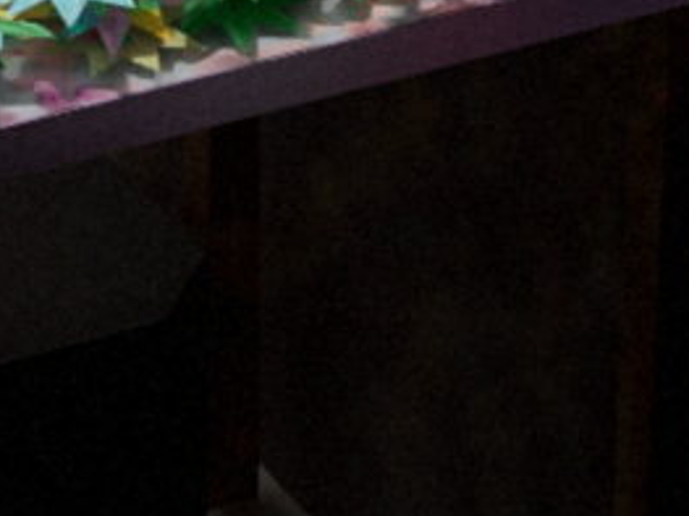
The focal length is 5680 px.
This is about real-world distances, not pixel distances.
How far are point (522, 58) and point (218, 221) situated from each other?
41.9 cm

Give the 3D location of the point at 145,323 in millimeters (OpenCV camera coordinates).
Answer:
(-131, 43, 3742)

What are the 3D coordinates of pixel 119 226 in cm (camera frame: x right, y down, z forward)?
(-15.3, -2.1, 384.8)

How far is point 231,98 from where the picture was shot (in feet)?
10.022

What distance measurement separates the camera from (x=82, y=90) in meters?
3.020

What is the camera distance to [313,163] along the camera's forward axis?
3.851 meters

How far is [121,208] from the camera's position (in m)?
3.869

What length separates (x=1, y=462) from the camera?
3.736m

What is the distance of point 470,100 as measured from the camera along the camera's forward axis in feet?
11.845

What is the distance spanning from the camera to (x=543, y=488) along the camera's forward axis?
11.981ft

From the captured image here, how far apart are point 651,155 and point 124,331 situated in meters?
0.563

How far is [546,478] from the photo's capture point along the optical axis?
364.5 cm

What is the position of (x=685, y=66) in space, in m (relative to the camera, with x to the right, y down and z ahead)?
(0.195, -0.109, 3.248)

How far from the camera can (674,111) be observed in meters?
3.260
